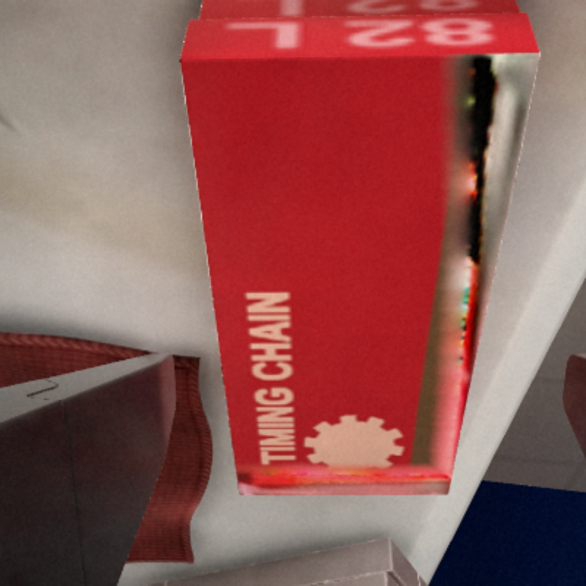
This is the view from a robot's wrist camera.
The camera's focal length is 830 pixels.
**Edge to edge, how wide is the red chain box located at (388,311)?**
Side to side, the width of the red chain box located at (388,311) is about 58 mm.

**How far back from the lens is the red chain box located at (388,311)?**
The depth of the red chain box located at (388,311) is 174 mm.

